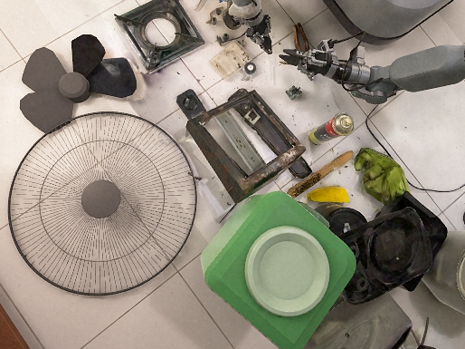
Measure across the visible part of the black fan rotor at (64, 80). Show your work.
Actual size ≈ 30.9 cm
Edges: (20, 100), (115, 58)
Size in pixels = √((115 − 20)² + (100 − 58)²) = 104 px
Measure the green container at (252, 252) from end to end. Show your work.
Actual size ≈ 33.9 cm
Edges: (226, 221), (331, 307)
Size in pixels = √((331 − 226)² + (307 − 221)²) = 136 px
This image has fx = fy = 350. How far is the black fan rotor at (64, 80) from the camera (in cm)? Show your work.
Distance = focal length × actual size / size in pixels = 350 × 30.9 / 104 = 104.0 cm
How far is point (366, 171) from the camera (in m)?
1.132
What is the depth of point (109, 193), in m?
0.984
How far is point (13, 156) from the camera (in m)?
1.039
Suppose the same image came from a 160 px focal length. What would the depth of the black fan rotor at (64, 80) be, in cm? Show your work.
Distance = focal length × actual size / size in pixels = 160 × 30.9 / 104 = 47.5 cm
